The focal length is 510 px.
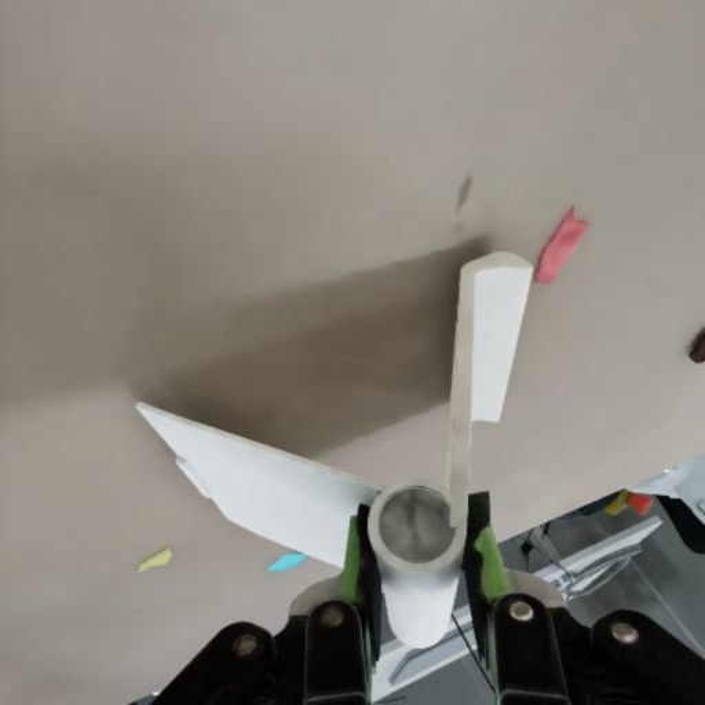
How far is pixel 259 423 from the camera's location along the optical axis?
220mm

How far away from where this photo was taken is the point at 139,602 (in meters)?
0.293

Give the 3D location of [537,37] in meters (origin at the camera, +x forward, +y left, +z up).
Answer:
(0.146, -0.053, 0.090)

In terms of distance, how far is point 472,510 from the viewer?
14.5cm

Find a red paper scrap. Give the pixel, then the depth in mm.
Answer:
(563,234), 213 mm

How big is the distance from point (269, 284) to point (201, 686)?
0.112 metres

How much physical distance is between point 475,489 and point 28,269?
1.130 feet

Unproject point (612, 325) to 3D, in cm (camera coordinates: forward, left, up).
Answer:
(29.5, -15.0, 1.6)

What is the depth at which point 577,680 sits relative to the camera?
99 mm

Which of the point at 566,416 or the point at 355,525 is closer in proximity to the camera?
the point at 355,525

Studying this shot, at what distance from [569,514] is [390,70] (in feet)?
3.897

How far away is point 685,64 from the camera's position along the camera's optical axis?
0.578 feet

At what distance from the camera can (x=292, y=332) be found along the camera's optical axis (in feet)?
0.620

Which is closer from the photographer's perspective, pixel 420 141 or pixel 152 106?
pixel 152 106

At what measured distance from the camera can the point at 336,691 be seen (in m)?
0.094

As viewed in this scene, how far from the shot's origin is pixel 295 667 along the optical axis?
0.107m

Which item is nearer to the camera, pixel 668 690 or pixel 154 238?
pixel 668 690

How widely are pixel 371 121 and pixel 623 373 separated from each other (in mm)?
291
